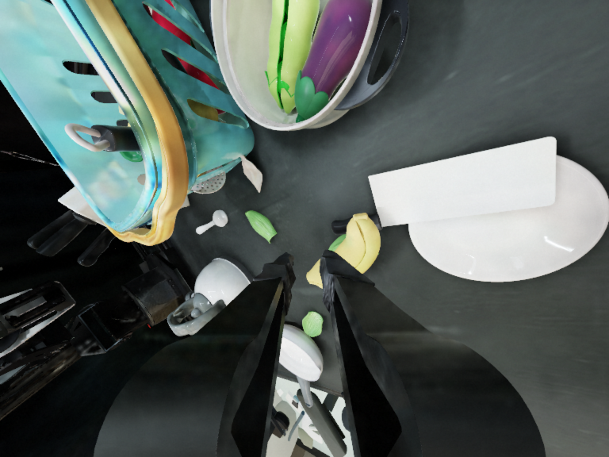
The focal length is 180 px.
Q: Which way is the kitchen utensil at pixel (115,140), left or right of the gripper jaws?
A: Should be left.
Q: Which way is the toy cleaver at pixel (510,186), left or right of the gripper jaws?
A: Should be right.
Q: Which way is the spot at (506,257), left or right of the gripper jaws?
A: Should be right.
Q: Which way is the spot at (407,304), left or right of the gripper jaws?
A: Should be right.
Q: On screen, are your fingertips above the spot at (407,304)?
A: Yes.
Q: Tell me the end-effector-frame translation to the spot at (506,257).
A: The gripper should go 6.1 inches to the right, 0.8 inches down and 1.1 inches forward.
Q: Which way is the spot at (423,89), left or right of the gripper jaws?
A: Should be right.
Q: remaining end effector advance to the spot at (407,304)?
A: Approximately 2.3 inches.
